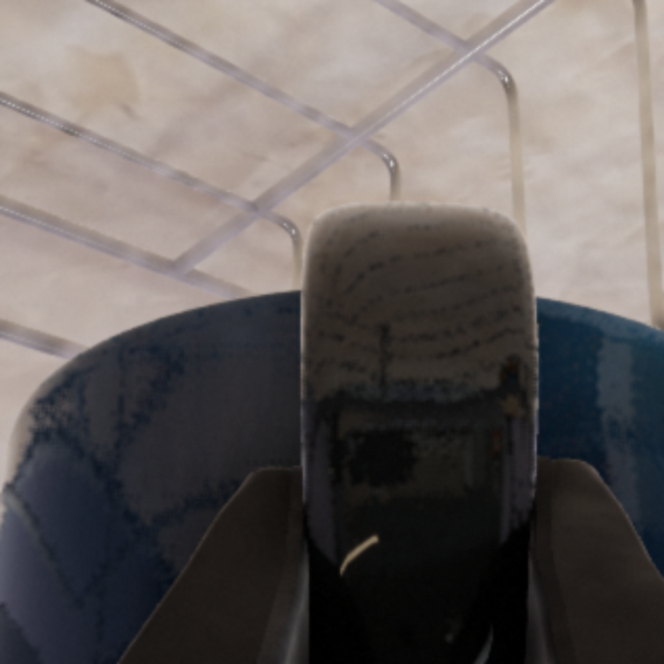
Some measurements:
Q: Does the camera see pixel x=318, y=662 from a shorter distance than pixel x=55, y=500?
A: yes
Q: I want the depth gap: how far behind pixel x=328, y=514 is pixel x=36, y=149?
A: 8.8 inches
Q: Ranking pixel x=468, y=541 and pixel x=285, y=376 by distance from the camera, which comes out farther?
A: pixel x=285, y=376
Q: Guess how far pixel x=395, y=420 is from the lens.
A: 3.3 inches
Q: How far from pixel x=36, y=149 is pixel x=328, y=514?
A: 9.4 inches
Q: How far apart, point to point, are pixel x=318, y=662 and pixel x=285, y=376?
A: 1.8 inches
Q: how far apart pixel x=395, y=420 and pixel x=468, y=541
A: 0.3 inches
